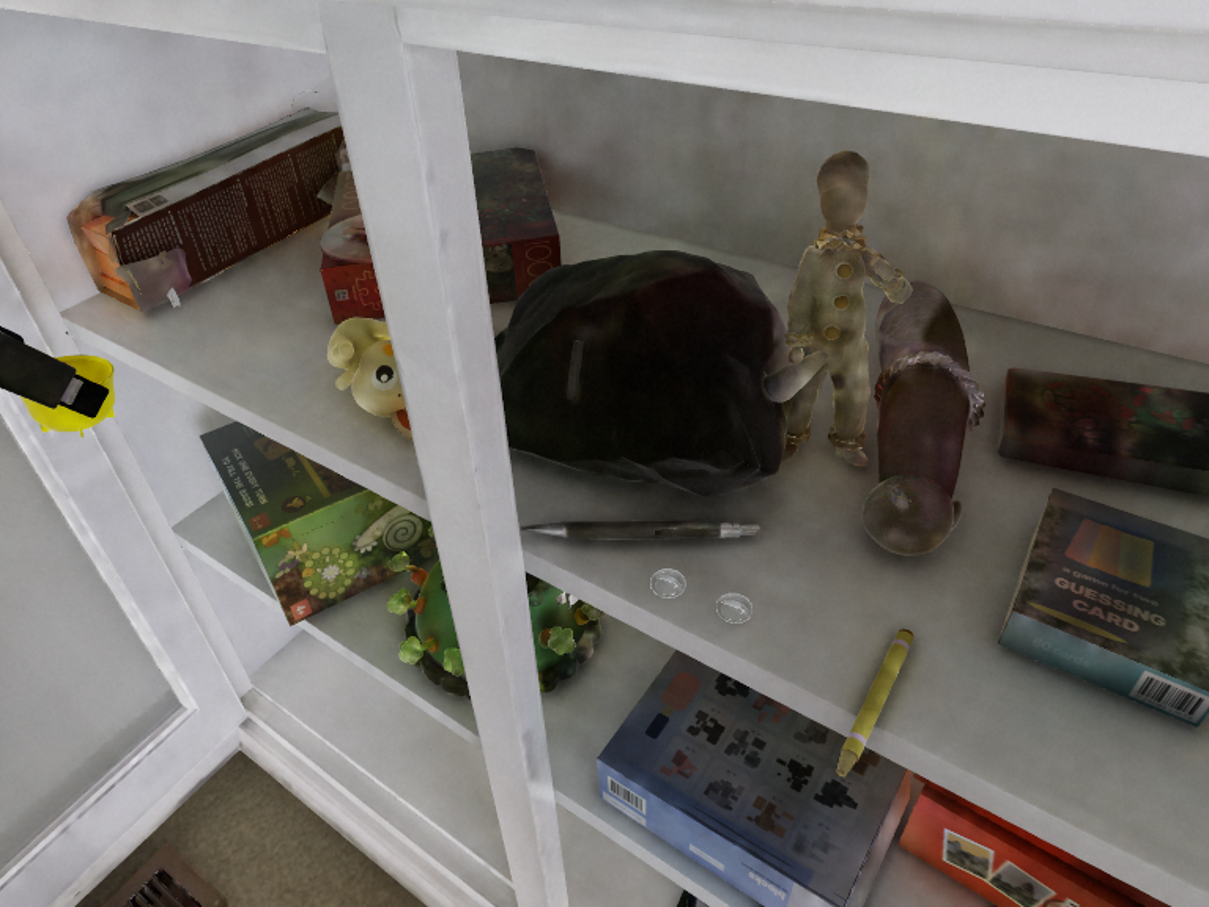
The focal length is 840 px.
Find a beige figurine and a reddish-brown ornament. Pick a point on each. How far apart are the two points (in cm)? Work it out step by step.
Beige figurine: at (833, 273), depth: about 45.9 cm
Reddish-brown ornament: at (924, 340), depth: about 53.5 cm
Gap in the image plane: about 9.1 cm
Depth gap = 53.5 - 45.9 = 7.6 cm
Distance = sqrt(gap in the image plane^2 + depth gap^2) = sqrt(9.1^2 + 7.6^2) = 11.9 cm
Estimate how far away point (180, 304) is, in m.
0.777
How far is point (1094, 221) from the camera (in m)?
0.576
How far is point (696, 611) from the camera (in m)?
0.455
